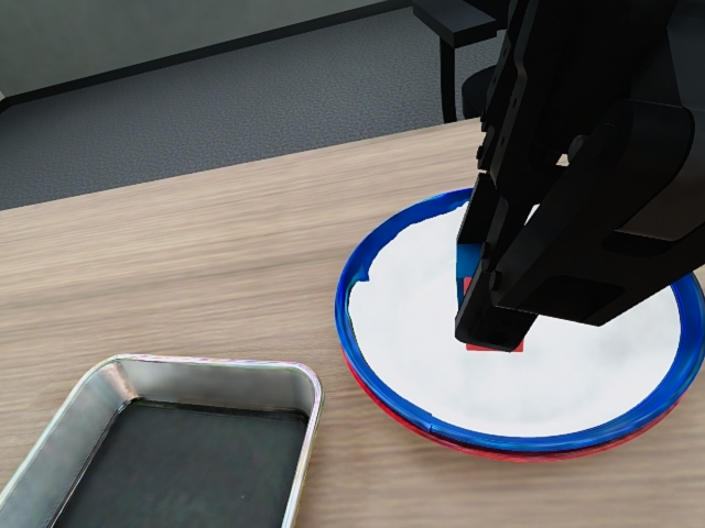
The distance from the camera to the grey tray near (272, 384) is 201 millimeters.
Of the spot at pixel (485, 229) and the spot at pixel (492, 69), the more remote from the camera is the spot at pixel (492, 69).
The range from the camera to the spot at pixel (596, 61) is 77 millimeters.
Along the camera's viewing axis, the spot at pixel (540, 274) is 86 millimeters out.
Depth-wise, the spot at pixel (143, 471) exceeds the spot at pixel (585, 217) by 131 millimeters.
